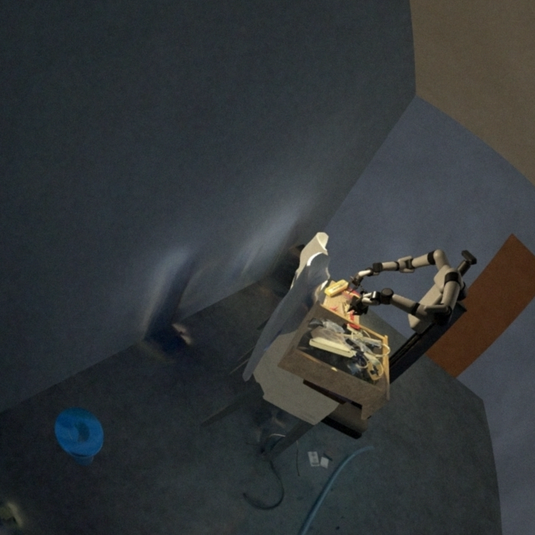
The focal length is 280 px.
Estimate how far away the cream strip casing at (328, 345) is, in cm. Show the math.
True span ≈ 18.6 cm
Endpoints: (310, 339), (353, 354)
Span in the image = sqrt((353 - 310)^2 + (354 - 339)^2) = 46 px
Depth = focal length * true span / span in the image = 280 * 18.6 / 46 = 113.2 cm
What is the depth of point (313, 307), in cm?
133.4
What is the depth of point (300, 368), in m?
1.07
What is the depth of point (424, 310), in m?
1.17
